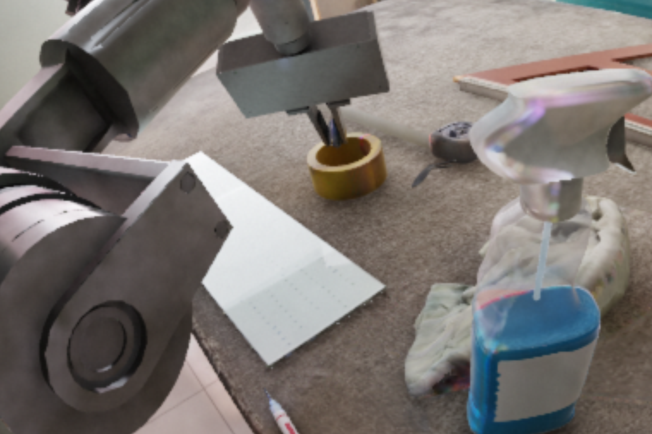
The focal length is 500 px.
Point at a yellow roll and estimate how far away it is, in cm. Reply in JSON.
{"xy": [337, 177], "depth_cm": 62.3}
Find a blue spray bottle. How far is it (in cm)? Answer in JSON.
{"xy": [529, 390], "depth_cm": 28.1}
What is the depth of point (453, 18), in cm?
121.9
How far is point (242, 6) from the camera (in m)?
0.285
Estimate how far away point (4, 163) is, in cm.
19.1
